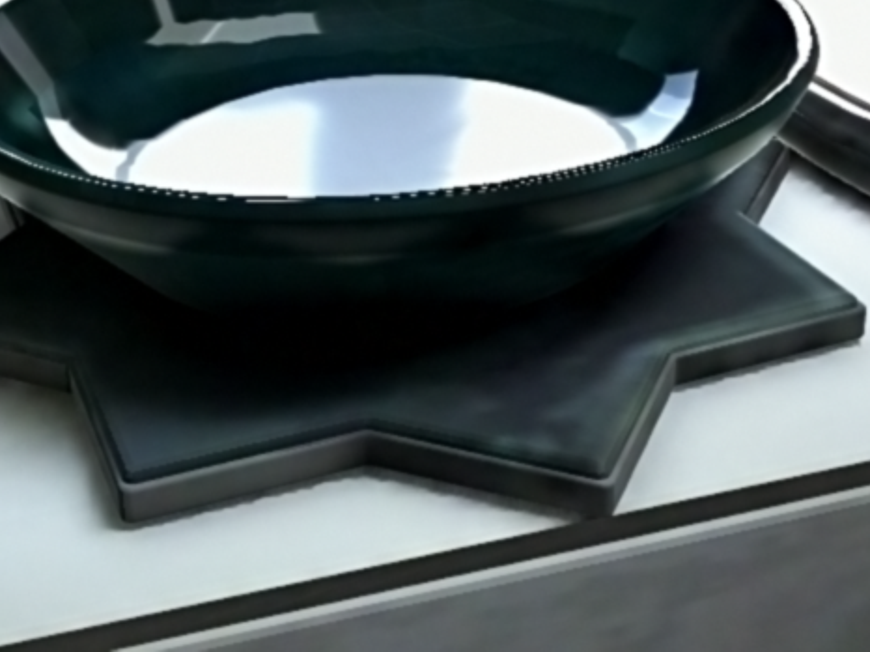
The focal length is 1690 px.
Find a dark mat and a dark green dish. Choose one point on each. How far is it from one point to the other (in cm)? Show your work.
Dark mat: pixel (258, 413), depth ≈ 20.7 cm
Dark green dish: pixel (546, 150), depth ≈ 26.1 cm
Difference across the image ≈ 5.2 cm
Depth difference = 26.1 - 20.7 = 5.4 cm
Total distance = √(difference across the image² + depth difference²) = √(5.2² + 5.4²) = 7.5 cm
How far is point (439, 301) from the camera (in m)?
0.217
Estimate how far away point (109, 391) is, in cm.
21.3
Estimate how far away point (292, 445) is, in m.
0.202
